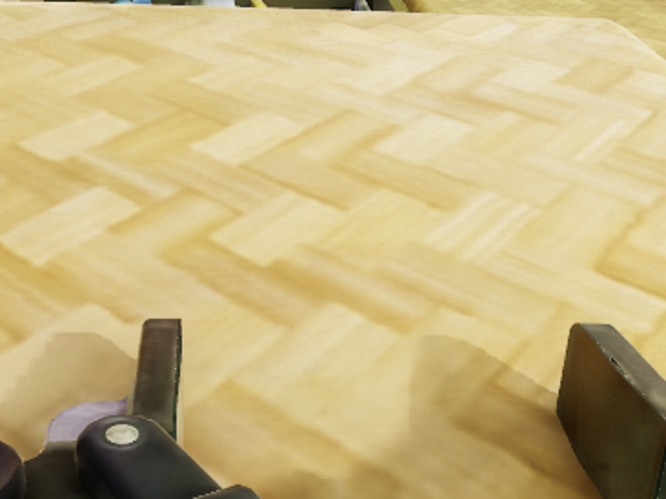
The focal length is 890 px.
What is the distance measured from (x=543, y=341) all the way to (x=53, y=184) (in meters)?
0.13

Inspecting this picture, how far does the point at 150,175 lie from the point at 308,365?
0.09 m

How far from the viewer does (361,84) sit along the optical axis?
1.028 feet

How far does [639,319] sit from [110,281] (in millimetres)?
115

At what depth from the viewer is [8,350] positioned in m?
0.17

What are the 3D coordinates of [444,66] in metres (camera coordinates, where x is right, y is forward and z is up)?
(0.040, 0.337, 0.067)

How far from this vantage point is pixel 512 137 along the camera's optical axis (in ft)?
0.93

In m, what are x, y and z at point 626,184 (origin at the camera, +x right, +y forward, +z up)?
(0.080, 0.262, 0.018)

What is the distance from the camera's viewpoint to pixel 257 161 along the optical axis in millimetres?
252

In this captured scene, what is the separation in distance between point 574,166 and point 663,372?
3.75 inches

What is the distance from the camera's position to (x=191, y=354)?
0.17m

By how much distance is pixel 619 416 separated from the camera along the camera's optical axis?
145mm

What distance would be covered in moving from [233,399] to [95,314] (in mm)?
39

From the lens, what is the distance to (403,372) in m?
0.18

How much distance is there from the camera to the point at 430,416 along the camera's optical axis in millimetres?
166

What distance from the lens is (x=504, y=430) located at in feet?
0.54

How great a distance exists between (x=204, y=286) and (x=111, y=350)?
30 mm

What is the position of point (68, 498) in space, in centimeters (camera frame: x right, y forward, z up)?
(-3.3, 10.8, -3.1)
